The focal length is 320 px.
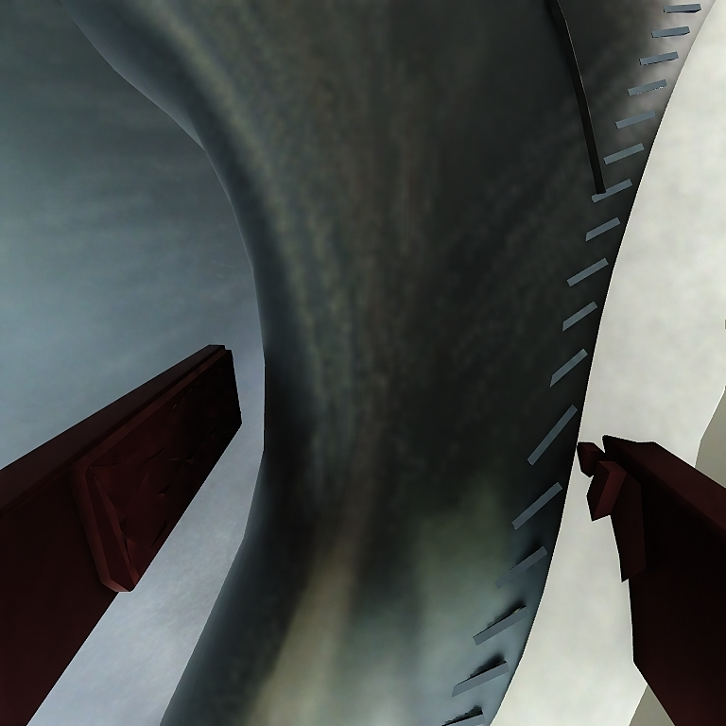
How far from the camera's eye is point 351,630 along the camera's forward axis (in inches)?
1.47

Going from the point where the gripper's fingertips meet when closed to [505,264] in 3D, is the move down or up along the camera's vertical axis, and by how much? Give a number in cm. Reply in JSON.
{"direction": "up", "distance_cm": 2.1}

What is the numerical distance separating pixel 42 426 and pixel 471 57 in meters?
0.30

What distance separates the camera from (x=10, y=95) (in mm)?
159

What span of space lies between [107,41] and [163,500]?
0.10 metres

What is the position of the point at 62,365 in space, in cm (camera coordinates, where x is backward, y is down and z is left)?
(-20.9, 0.2, 19.8)

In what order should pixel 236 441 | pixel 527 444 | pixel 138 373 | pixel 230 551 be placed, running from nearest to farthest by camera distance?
1. pixel 527 444
2. pixel 138 373
3. pixel 236 441
4. pixel 230 551

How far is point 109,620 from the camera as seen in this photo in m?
0.29

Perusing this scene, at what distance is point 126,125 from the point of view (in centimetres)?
19.3

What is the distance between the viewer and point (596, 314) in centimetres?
4.7

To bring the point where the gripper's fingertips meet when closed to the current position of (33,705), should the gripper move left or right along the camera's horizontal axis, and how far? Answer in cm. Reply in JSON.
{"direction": "left", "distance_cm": 3.3}

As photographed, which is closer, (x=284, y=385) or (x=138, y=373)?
(x=284, y=385)

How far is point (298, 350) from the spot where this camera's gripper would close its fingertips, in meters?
0.03

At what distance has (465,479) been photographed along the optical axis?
0.04 metres

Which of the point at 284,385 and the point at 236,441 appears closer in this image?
the point at 284,385

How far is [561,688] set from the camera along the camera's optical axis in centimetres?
3.7

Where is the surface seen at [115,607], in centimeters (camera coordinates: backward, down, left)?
(-29.5, 22.8, 23.1)

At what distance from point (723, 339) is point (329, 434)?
0.180ft

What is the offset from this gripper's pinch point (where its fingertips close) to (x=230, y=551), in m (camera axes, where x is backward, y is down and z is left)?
(-0.300, 0.220, 0.159)

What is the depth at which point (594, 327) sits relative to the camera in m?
0.05

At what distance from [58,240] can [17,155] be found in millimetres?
42

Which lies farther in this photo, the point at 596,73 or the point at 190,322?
the point at 190,322

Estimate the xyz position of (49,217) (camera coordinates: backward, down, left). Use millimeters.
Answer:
(-183, -84, 181)

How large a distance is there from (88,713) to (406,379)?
1.697ft

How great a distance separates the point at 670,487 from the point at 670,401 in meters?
0.01

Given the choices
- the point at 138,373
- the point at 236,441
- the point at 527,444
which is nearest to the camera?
the point at 527,444

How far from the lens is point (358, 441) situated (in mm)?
41
